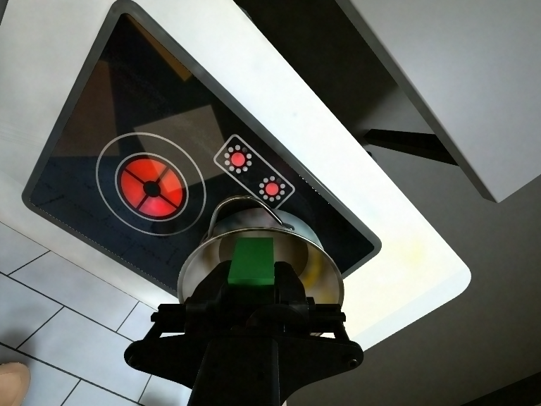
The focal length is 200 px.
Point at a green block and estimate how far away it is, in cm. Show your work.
Pixel: (260, 286)
Opposite edges: (229, 270), (274, 270)
Apparent size = 274 − 229 = 45 px
Physical size ≈ 2.6 cm
Depth = focal length × physical size ÷ apparent size = 200 × 2.6 ÷ 45 = 11.6 cm
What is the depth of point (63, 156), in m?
0.16
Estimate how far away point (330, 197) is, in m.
0.17
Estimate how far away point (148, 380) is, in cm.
18.5
